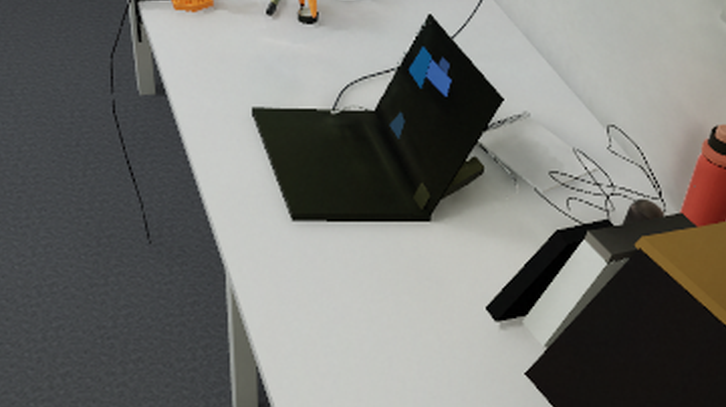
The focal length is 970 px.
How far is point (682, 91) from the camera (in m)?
1.773
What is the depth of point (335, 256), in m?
1.619
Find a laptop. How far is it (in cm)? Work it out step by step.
Location: (319, 182)
Opposite edges: (282, 195), (491, 85)
Apparent size = sqrt((491 - 282)**2 + (195 - 85)**2) = 236 px
Physical size ~ 41.4 cm
Distance from the camera = focal length * physical size / apparent size = 970 * 41.4 / 236 = 170.2 cm
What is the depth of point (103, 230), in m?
2.664
